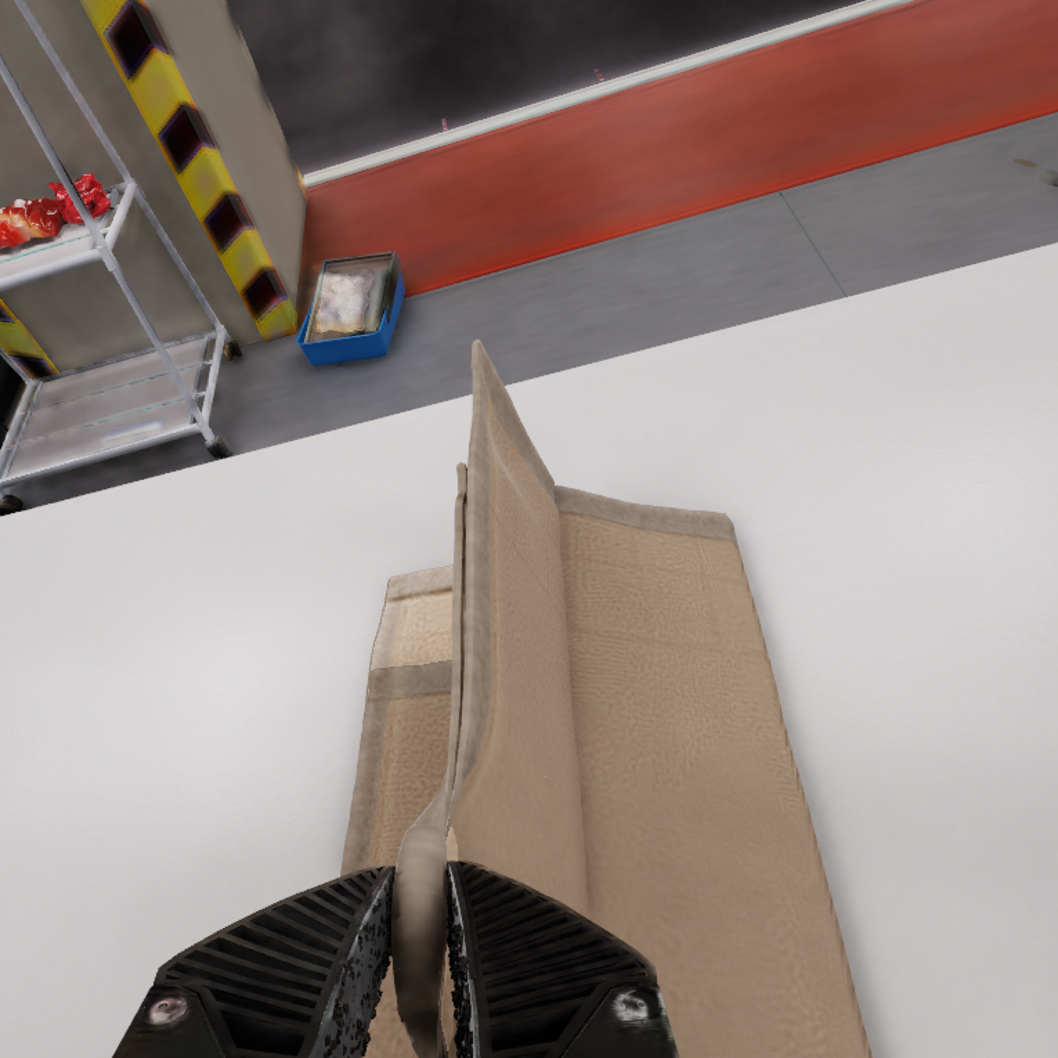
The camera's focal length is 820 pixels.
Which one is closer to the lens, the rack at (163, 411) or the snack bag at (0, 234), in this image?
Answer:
snack bag
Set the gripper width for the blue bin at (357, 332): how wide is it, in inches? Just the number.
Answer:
9.2
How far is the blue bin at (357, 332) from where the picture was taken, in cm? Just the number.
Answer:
193.4
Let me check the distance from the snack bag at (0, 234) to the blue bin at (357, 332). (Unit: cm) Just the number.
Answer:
73.2
